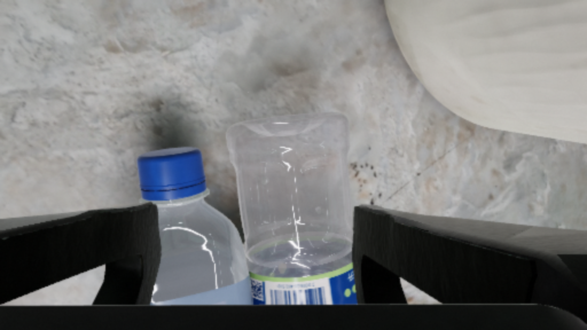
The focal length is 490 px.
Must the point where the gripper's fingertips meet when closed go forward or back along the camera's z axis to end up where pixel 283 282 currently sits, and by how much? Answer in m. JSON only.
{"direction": "forward", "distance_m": 0.123}

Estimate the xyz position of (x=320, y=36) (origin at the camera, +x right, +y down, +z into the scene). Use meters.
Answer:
(0.016, -0.074, 0.280)

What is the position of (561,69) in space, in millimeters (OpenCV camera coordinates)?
(111, -40, 201)

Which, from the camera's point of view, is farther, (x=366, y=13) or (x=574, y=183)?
(x=574, y=183)

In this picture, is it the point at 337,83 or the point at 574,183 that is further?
the point at 574,183

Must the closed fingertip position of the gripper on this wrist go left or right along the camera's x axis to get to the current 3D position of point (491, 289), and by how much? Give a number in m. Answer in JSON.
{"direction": "right", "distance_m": 0.024}

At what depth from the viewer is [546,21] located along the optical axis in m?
0.192

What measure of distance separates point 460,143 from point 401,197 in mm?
57

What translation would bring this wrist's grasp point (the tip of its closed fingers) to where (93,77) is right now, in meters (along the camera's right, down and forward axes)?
(-0.090, -0.057, 0.133)

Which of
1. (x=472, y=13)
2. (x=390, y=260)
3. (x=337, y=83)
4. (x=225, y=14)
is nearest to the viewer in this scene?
(x=390, y=260)

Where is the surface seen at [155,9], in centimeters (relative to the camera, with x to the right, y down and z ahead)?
(-7.0, -7.8, 24.5)

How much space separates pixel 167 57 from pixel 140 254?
178 millimetres

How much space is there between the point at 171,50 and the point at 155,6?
2.3 cm

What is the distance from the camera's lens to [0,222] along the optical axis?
2.38 inches

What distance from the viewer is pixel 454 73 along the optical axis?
267 millimetres

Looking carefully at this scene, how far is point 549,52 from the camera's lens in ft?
0.655

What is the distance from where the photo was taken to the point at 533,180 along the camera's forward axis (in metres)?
0.358

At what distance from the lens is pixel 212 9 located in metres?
0.255

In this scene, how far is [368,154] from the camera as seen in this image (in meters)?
0.302

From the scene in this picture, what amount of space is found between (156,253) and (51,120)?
16.3 cm

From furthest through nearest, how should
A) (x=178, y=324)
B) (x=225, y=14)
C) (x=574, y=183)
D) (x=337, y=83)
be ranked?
(x=574, y=183) → (x=337, y=83) → (x=225, y=14) → (x=178, y=324)

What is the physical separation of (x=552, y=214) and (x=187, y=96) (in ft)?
0.941

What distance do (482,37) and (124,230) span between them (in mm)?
200

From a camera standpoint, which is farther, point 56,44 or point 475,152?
point 475,152

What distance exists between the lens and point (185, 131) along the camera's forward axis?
10.15 inches

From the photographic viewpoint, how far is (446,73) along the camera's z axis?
273 millimetres

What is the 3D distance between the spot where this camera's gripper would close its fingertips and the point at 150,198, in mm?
126
